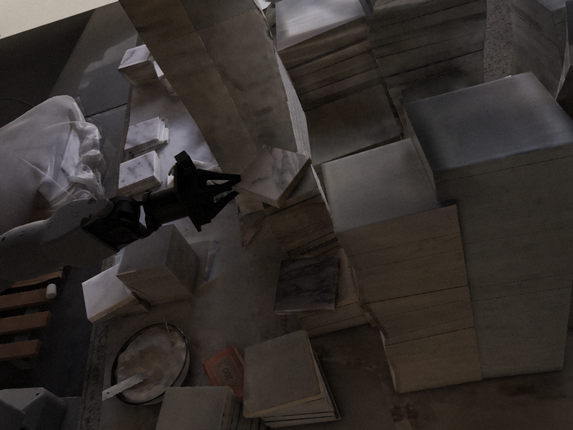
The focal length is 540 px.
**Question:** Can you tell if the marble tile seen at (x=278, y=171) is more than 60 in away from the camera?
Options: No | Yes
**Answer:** No

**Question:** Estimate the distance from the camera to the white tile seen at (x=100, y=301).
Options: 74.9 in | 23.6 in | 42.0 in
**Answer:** 42.0 in

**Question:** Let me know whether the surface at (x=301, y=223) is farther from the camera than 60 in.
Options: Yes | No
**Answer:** No

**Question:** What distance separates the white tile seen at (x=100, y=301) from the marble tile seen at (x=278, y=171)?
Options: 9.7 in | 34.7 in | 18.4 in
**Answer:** 18.4 in

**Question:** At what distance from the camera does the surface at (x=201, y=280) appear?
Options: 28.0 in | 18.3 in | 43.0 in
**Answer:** 43.0 in

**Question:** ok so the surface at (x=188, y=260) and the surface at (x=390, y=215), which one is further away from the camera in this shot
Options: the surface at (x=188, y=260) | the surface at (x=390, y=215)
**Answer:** the surface at (x=188, y=260)

